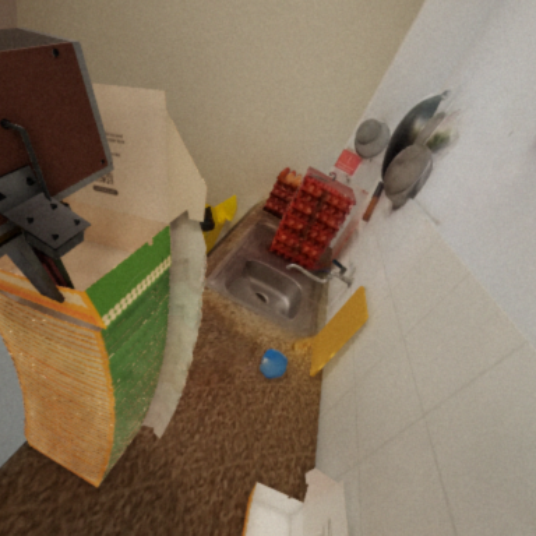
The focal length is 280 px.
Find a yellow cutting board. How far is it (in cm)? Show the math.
Location: (339, 331)
Opposite edges: (311, 362), (365, 300)
Size in pixels = sqrt((365 - 311)^2 + (362 - 300)^2) = 82 px
Physical size ≈ 30.3 cm
Depth = focal length * physical size / size in pixels = 280 * 30.3 / 82 = 103.5 cm
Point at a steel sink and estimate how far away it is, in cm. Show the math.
Location: (251, 260)
Opposite edges: (227, 254), (313, 299)
Size in pixels = sqrt((313 - 227)^2 + (299 - 254)^2) = 97 px
Physical size ≈ 47.0 cm
Depth = focal length * physical size / size in pixels = 280 * 47.0 / 97 = 135.7 cm
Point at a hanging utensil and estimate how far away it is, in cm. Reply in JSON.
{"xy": [436, 120], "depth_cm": 103.0}
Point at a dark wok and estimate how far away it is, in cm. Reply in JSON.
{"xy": [418, 113], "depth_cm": 116.7}
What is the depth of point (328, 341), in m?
1.01
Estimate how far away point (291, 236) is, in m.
1.53
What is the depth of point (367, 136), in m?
1.53
